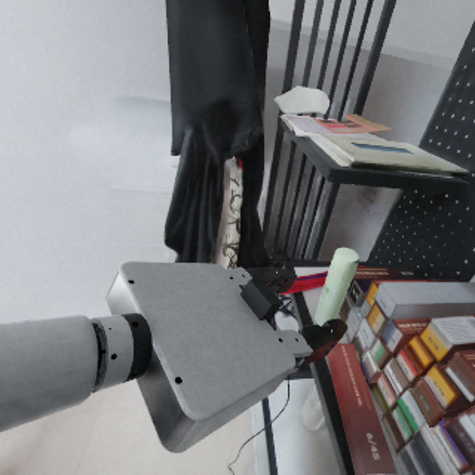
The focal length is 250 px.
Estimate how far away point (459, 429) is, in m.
0.27
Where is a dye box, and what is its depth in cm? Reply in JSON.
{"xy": [403, 302], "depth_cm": 37.8}
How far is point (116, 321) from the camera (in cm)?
17.5
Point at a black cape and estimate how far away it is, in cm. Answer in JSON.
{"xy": [214, 74], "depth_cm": 69.4}
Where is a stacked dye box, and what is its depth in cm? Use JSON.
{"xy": [404, 400], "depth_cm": 36.0}
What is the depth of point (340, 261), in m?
0.46
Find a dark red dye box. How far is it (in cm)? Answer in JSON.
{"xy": [371, 441], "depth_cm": 35.3}
